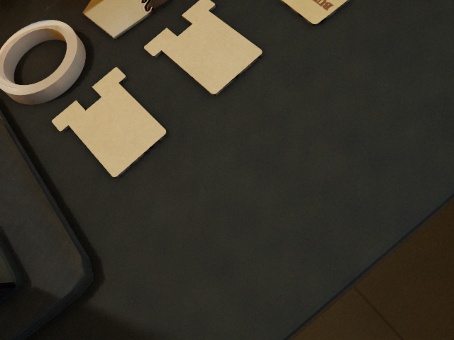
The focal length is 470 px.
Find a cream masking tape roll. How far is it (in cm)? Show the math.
Pixel: (72, 59)
Edge pixels: (2, 90), (76, 35)
Span in the image = sqrt((76 - 2)^2 + (90 - 35)^2) = 92 px
Actual span: about 9.5 cm
Distance from the camera = focal length * actual span / span in the image = 470 * 9.5 / 92 = 48.5 cm
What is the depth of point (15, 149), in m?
0.44
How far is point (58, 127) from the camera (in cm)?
46.4
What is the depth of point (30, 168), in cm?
43.3
